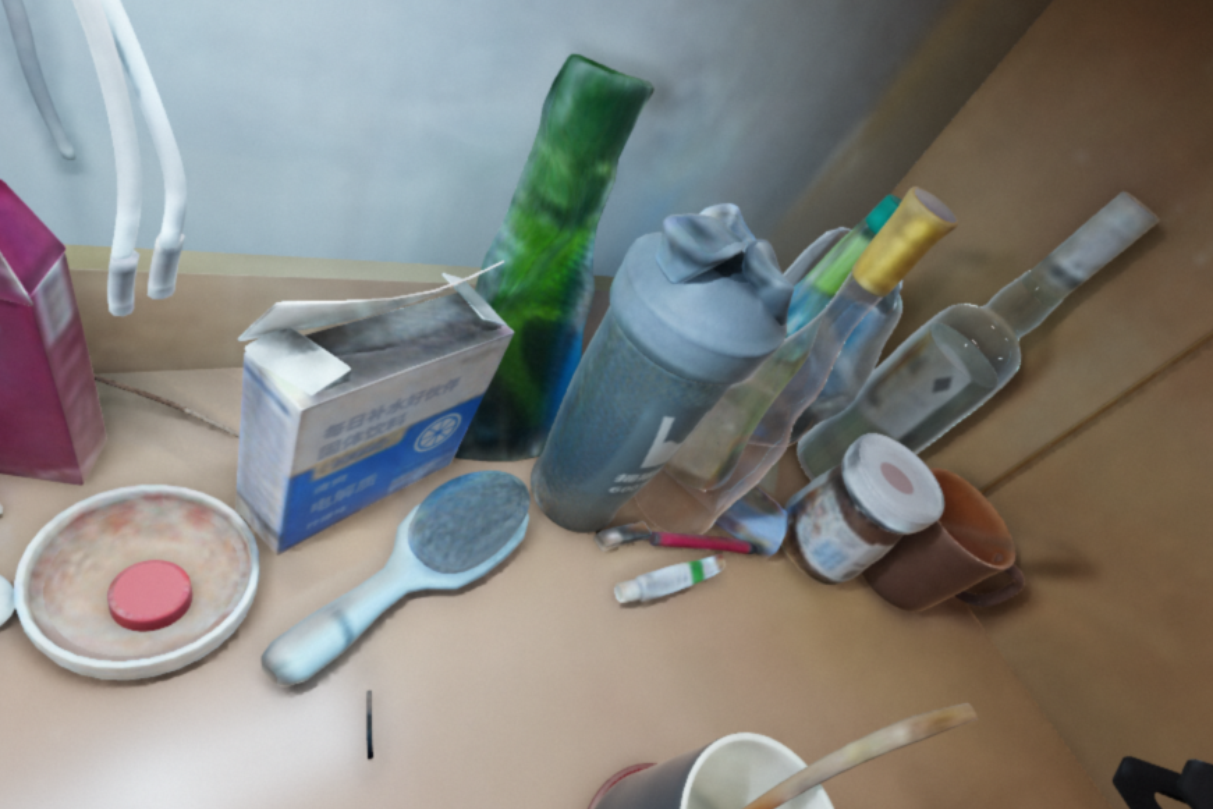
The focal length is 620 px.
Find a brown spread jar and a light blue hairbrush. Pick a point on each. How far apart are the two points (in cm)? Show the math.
Brown spread jar: at (861, 499), depth: about 46.2 cm
Light blue hairbrush: at (492, 515), depth: about 37.9 cm
Offset across the image: about 25.7 cm
Depth offset = 46.2 - 37.9 = 8.3 cm
Total distance = sqrt(offset across the image^2 + depth offset^2) = sqrt(25.7^2 + 8.3^2) = 27.0 cm
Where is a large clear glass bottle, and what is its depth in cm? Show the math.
Position in the image: (986, 346)
Edges: (949, 306), (1009, 379)
Apparent size = sqrt((1009 - 949)^2 + (379 - 306)^2) = 94 px
Real size: about 7.5 cm
Depth = focal length * real size / apparent size = 620 * 7.5 / 94 = 49.5 cm
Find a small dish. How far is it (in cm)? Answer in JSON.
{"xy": [56, 613], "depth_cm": 27.8}
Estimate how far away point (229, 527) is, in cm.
33.2
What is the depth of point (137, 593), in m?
0.285
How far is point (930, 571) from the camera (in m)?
0.512
